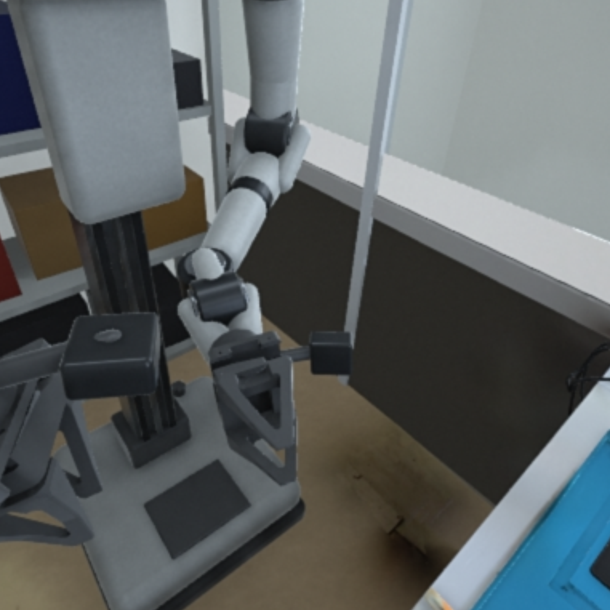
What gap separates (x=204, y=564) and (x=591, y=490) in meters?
0.781

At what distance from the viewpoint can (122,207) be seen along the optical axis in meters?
0.668

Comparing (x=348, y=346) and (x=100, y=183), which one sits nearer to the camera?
(x=348, y=346)

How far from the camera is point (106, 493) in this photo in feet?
3.740

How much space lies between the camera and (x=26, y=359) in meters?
0.228

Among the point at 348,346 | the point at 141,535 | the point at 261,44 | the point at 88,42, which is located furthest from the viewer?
the point at 141,535

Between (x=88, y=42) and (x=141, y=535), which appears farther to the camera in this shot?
(x=141, y=535)

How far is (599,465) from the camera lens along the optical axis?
2.286ft

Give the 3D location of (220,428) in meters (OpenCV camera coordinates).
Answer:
(-0.232, 0.323, 1.298)

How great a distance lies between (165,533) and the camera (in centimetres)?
107.3

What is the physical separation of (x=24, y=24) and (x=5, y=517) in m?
0.501

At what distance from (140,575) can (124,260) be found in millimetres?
656

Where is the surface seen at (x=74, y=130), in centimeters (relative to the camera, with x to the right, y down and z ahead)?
(-28.6, -21.7, 57.2)

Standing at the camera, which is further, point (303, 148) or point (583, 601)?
point (303, 148)

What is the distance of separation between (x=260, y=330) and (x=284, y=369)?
9.8 centimetres

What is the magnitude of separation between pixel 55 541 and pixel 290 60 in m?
0.590

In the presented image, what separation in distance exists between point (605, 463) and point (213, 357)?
59.7 centimetres

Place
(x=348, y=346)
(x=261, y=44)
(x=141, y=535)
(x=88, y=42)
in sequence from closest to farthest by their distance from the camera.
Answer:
(x=348, y=346) < (x=88, y=42) < (x=261, y=44) < (x=141, y=535)

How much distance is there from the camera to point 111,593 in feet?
3.267

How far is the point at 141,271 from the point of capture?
0.889 m

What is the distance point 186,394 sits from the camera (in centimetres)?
137.7

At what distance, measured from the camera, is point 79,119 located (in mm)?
568

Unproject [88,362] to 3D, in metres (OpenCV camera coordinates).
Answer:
(-0.099, 0.025, 0.217)
